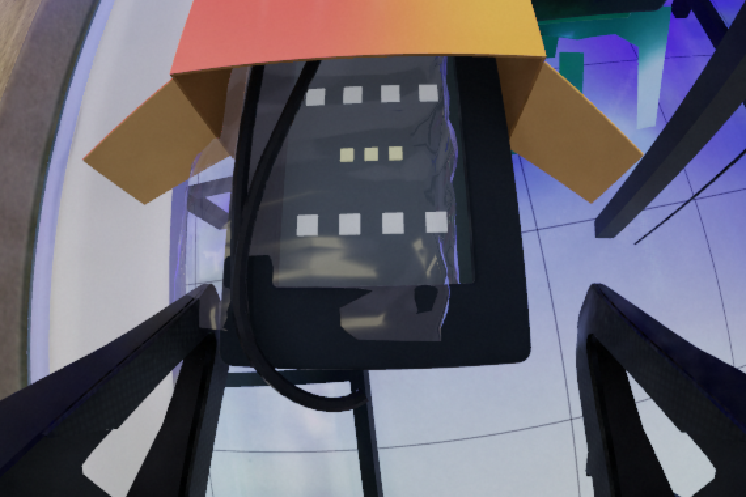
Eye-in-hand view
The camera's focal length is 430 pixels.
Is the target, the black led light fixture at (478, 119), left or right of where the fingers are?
right
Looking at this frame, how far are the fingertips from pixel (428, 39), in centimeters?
approx. 6.0 cm
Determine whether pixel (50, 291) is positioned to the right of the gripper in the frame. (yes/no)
no
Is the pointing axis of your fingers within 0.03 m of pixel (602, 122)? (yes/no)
no
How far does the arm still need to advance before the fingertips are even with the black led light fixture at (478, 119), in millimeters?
approx. 29 mm
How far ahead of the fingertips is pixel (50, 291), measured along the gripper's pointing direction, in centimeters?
approx. 7.3 cm
